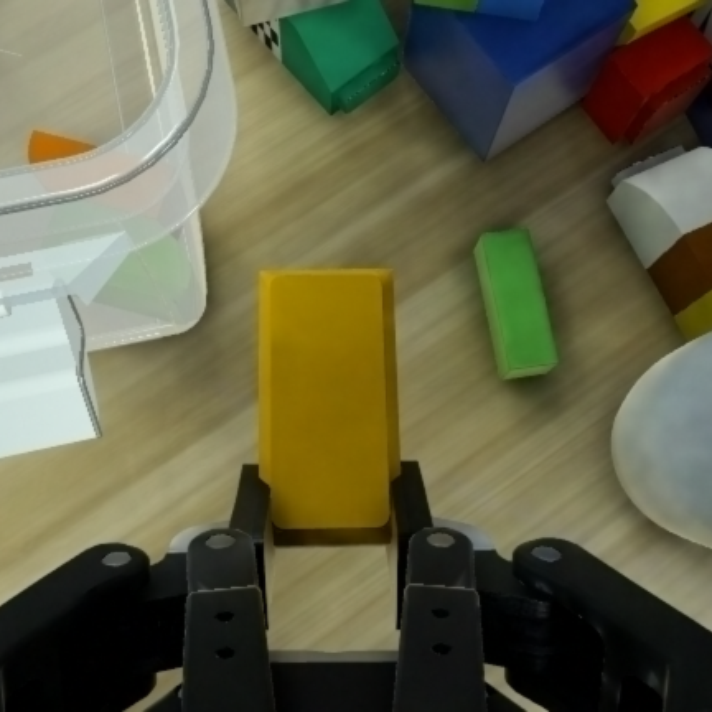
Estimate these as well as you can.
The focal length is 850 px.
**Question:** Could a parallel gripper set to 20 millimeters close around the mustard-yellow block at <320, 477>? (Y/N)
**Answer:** N

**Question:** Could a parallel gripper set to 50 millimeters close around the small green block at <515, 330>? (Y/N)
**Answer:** Y

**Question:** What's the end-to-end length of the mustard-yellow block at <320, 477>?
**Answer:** 63 millimeters

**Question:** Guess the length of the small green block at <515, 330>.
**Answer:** 50 millimeters

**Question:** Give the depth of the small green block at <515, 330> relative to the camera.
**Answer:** 276 millimeters

